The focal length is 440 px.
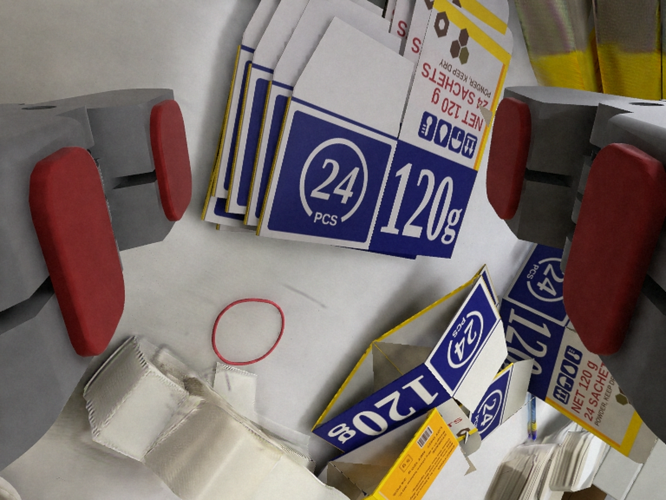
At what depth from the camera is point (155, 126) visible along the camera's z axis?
4.22 inches

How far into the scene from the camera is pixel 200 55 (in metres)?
0.195

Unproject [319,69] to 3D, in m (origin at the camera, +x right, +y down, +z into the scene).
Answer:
(-0.006, -0.087, 0.212)

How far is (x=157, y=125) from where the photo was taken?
10.7 cm

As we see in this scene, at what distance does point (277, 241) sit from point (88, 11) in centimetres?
13.8

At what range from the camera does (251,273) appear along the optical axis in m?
0.253

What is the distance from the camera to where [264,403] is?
0.977ft

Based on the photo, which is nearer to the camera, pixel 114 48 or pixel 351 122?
pixel 114 48

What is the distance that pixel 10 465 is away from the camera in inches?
8.04

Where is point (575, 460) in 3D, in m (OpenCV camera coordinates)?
(0.383, 0.332, 0.696)

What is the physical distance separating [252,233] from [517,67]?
0.834ft

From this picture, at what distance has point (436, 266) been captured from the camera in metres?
0.372

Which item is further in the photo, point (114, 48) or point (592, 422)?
point (592, 422)

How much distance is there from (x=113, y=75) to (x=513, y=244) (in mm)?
390

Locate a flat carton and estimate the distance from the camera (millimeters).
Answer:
(323, 13), 207 millimeters

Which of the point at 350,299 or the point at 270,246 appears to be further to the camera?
the point at 350,299

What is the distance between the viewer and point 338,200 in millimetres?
244

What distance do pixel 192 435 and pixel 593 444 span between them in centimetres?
74.0
